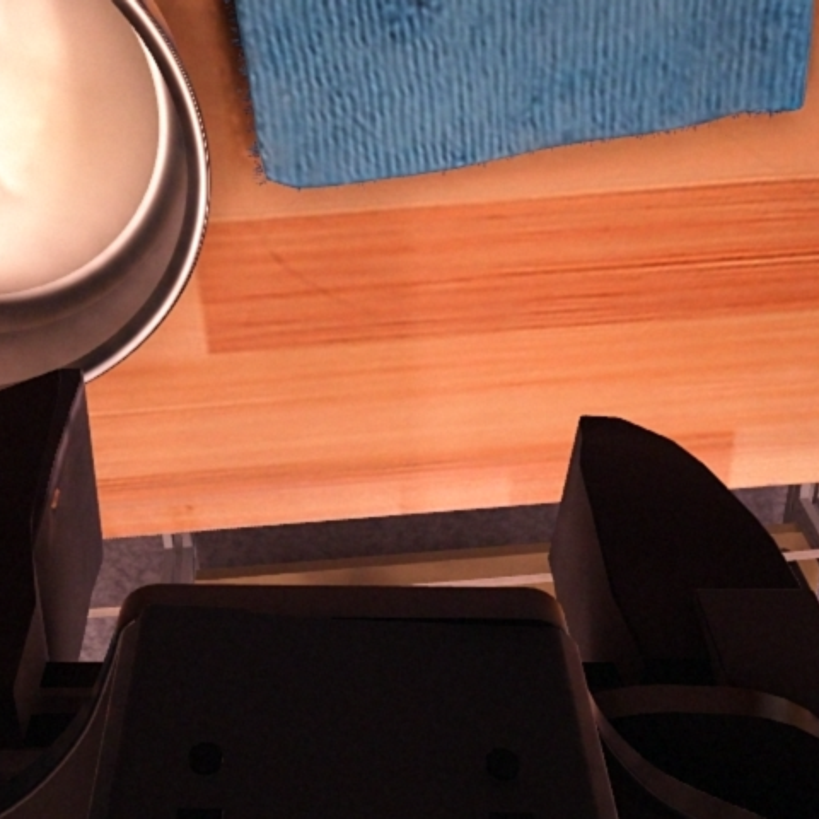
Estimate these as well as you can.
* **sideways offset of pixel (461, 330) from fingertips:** 1.1 in right.
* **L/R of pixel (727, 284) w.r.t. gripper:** Right.
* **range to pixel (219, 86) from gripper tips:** 4.6 in.
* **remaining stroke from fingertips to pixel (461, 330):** 4.6 in.
